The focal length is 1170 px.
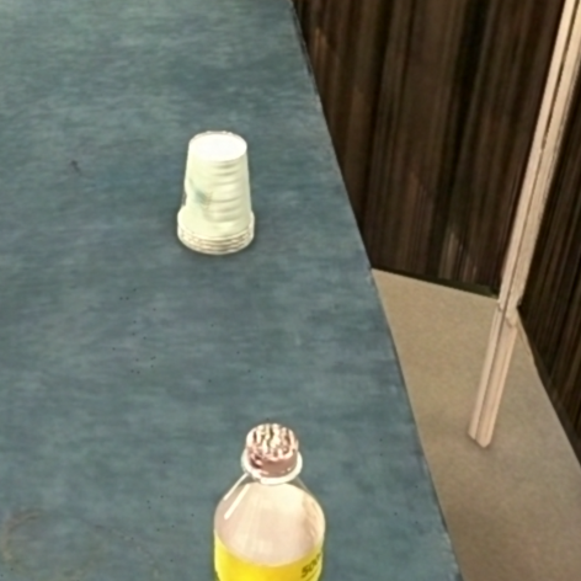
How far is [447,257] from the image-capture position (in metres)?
1.771

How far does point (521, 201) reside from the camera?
167.8 centimetres

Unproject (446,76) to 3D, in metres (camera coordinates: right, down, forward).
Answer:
(0.212, -0.291, 1.596)

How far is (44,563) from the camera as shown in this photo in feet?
2.623

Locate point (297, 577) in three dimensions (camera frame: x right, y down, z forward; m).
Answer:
(0.004, 0.157, 0.639)

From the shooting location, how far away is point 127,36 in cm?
144.7

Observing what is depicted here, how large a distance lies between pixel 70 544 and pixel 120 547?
0.113ft

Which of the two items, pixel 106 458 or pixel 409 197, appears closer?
pixel 106 458

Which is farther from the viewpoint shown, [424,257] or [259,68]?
[424,257]

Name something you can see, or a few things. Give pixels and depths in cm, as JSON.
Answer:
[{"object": "lemon drink bottle", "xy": [266, 549], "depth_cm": 62.3}]

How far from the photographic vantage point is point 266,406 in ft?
3.069

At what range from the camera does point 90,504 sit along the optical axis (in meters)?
0.844

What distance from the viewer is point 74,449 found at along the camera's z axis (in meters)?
0.885

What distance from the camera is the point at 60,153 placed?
1.221m

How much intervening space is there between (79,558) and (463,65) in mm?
991

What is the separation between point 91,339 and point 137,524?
210mm

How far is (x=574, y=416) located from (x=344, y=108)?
1.761 ft
